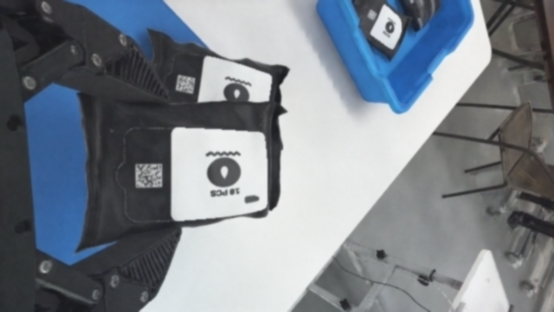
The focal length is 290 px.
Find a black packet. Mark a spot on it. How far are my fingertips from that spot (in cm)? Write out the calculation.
Where the fingertips would meet: at (165, 166), depth ≈ 19.3 cm
Black packet: at (139, 156), depth ≈ 16.2 cm
Ahead = object depth − fingertip depth = 16.2 − 19.3 = -3.1 cm
Right of the fingertips ≈ -0.3 cm
Down from the fingertips ≈ -0.7 cm
Distance = √(ahead² + right² + down²) = √((-3.1)² + (-0.3)² + (-0.7)²) = 3.2 cm
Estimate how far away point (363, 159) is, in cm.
53.7
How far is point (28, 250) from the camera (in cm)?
6.8
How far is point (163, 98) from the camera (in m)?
0.170
